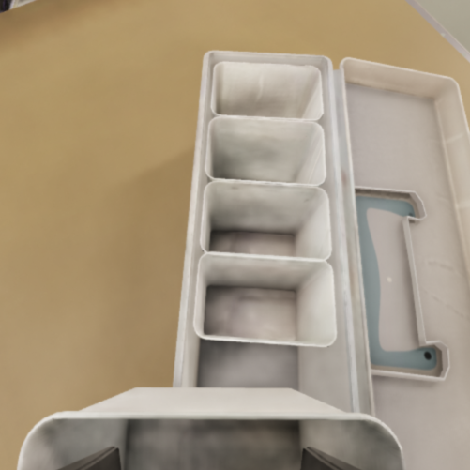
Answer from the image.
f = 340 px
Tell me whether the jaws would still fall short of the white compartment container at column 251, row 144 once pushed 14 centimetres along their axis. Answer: Yes
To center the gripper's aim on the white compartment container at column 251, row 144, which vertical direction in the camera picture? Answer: Up
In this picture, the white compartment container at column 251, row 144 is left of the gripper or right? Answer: Right
